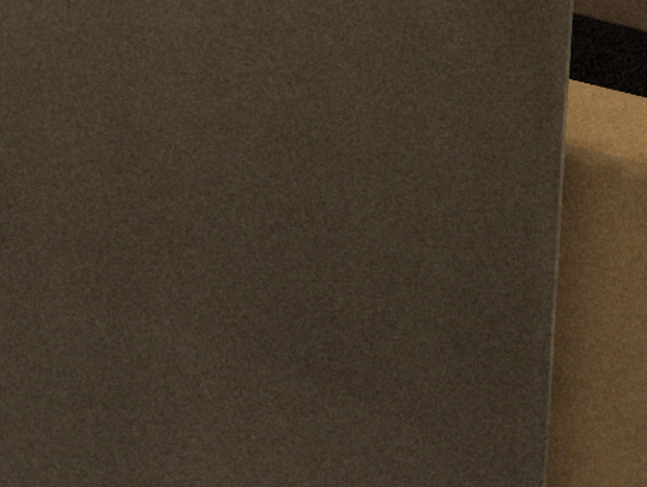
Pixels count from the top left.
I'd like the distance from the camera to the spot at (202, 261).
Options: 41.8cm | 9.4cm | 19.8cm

9.4cm

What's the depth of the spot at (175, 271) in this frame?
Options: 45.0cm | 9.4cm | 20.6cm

9.4cm

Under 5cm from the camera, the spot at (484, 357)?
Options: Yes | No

No

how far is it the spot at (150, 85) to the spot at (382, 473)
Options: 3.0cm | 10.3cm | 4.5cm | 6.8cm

3.0cm

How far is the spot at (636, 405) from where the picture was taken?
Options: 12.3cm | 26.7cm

12.3cm

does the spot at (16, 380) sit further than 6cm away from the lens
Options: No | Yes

Yes

